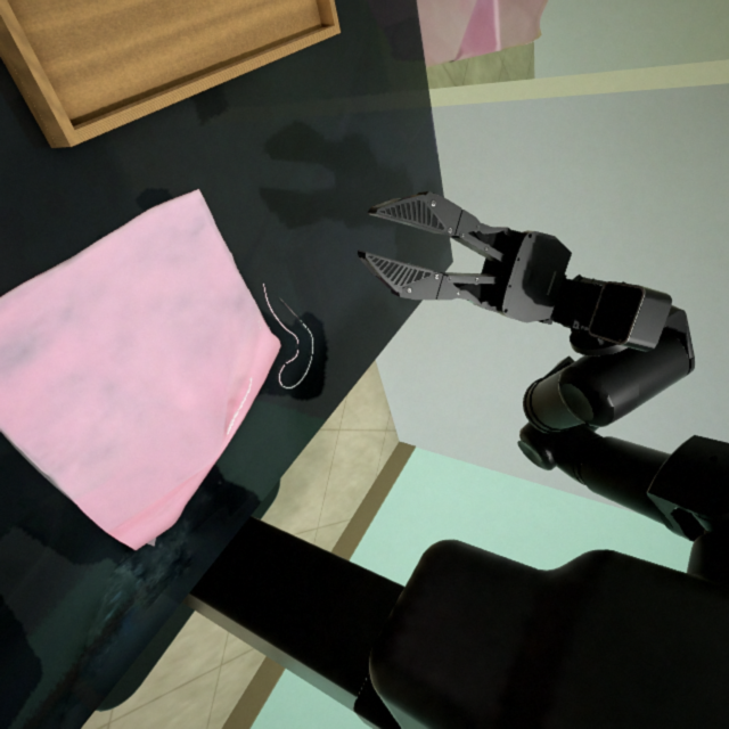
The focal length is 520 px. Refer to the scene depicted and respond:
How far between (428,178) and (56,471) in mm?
669

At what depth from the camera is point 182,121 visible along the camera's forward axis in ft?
1.460

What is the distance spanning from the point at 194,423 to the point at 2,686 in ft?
0.804

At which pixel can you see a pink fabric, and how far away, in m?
(95,376), 0.419 m

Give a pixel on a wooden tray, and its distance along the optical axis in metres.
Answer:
[38, 90], 0.330 metres

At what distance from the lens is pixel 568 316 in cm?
47.5

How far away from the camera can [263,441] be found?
61.2 cm

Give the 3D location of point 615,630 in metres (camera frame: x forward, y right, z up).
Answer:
(0.436, 0.211, -0.223)

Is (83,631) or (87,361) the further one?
(83,631)

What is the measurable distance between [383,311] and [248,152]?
1.110ft

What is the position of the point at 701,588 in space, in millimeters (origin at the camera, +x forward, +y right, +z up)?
(446, 289, -192)

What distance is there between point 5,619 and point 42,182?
326 mm

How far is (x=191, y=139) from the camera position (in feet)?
1.495

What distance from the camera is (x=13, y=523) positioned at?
388 millimetres

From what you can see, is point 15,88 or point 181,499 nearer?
point 15,88

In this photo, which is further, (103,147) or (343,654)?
(343,654)

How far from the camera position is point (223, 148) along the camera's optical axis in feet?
1.595

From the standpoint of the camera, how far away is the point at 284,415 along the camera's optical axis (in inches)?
25.00

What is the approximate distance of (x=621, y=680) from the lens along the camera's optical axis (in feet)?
1.338
